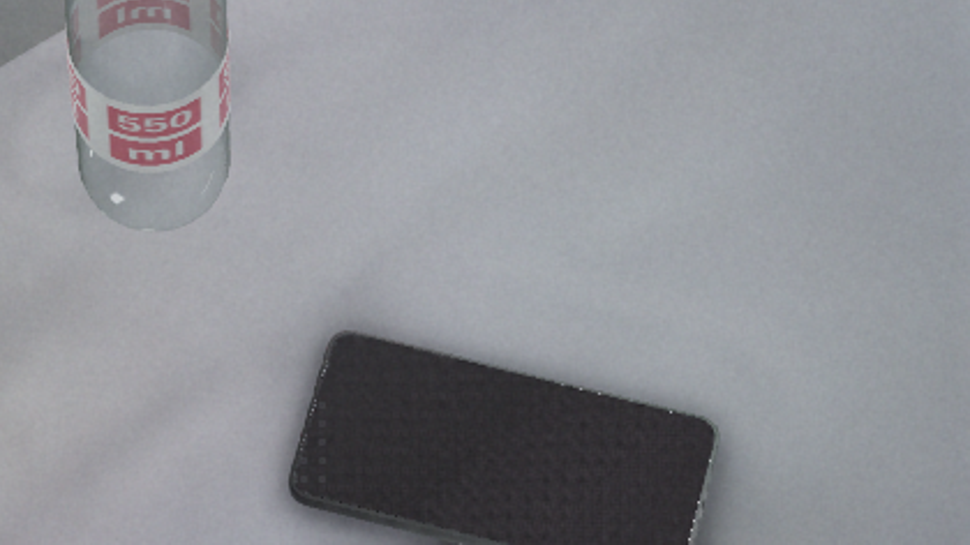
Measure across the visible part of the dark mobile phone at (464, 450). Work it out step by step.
Actual span ≈ 15.9 cm
Endpoints: (307, 412), (701, 509)
Span in the image = sqrt((701 - 307)^2 + (509 - 412)^2) = 406 px
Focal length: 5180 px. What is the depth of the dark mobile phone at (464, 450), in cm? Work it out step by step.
Depth = focal length * actual span / span in the image = 5180 * 15.9 / 406 = 202.9 cm
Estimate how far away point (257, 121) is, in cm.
211.7
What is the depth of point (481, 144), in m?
2.112
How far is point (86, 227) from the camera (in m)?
2.097
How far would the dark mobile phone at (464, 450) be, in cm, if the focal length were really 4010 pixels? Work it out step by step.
Depth = focal length * actual span / span in the image = 4010 * 15.9 / 406 = 157.0 cm
